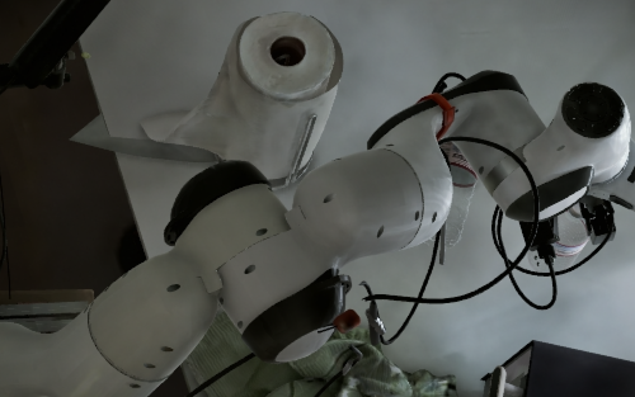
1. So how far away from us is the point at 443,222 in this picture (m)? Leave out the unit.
2.16
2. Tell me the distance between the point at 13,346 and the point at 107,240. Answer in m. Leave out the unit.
1.33
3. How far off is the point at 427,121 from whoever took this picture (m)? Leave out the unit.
2.23
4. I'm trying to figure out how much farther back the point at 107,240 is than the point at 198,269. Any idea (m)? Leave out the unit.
1.44
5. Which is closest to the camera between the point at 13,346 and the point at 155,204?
point at 13,346
